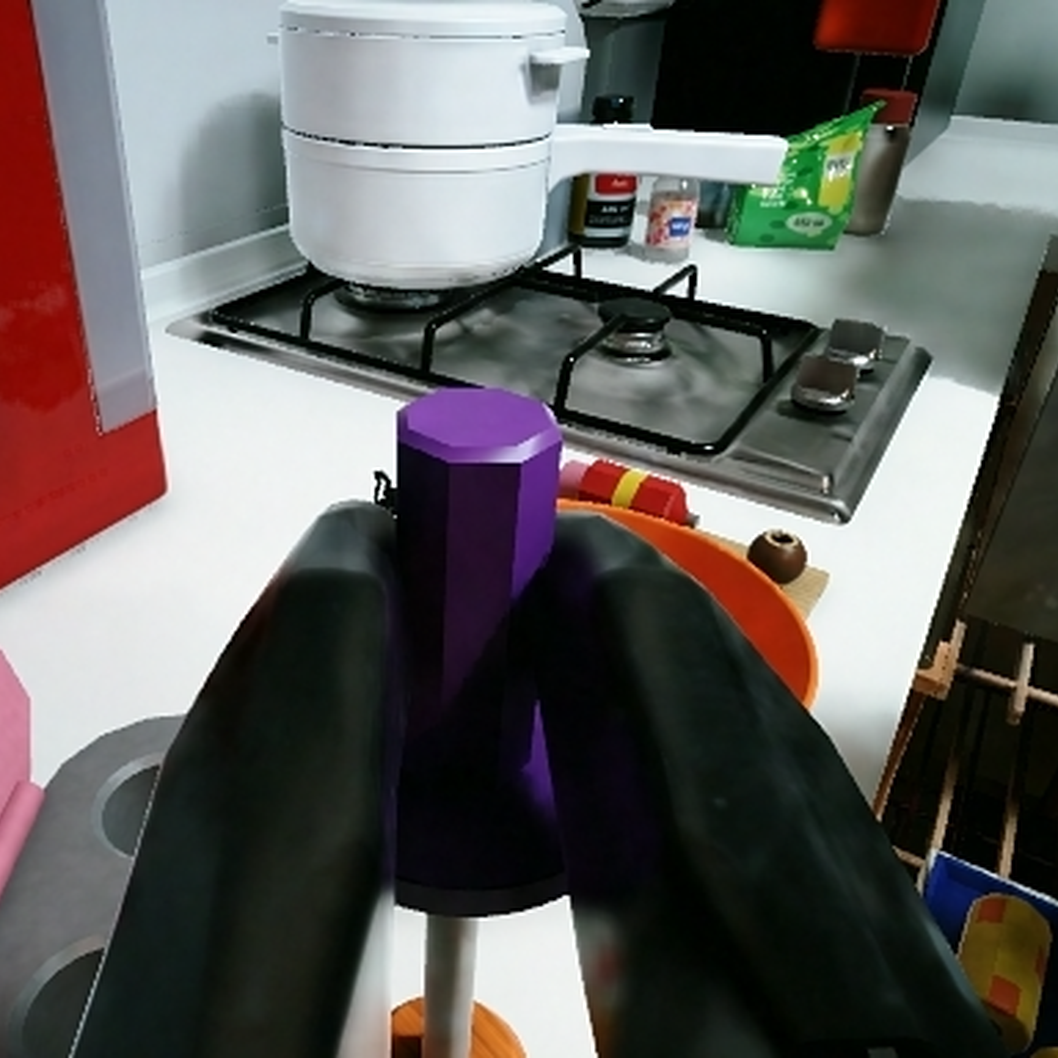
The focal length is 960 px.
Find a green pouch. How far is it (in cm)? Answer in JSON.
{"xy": [819, 191], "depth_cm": 90.4}
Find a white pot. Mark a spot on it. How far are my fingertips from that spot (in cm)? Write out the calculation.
Where the fingertips would meet: at (464, 543), depth ≈ 10.7 cm
White pot: at (376, 172), depth ≈ 61.8 cm
Ahead = object depth - fingertip depth = 61.8 - 10.7 = 51.1 cm
Right of the fingertips ≈ -2.7 cm
Down from the fingertips ≈ -23.2 cm
Total distance = √(ahead² + right² + down²) = √(51.1² + (-2.7)² + (-23.2)²) = 56.2 cm
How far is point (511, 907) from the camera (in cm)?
9.5
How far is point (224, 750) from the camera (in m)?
0.062
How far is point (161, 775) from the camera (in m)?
0.066
